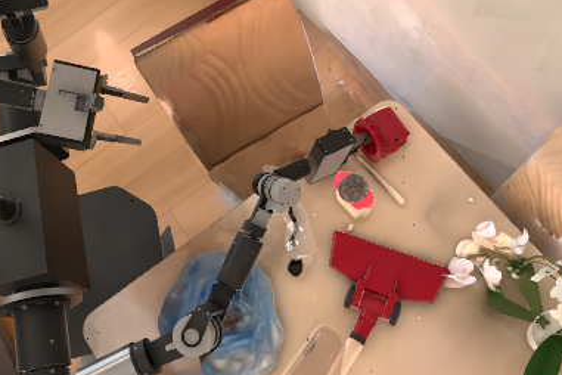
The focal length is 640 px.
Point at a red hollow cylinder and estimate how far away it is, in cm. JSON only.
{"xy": [381, 124], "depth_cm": 147.0}
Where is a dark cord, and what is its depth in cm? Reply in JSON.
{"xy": [300, 232], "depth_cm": 147.3}
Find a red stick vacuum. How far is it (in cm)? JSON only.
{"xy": [412, 281], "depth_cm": 137.8}
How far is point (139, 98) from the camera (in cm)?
114.3
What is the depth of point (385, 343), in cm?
138.0
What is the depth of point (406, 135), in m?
1.465
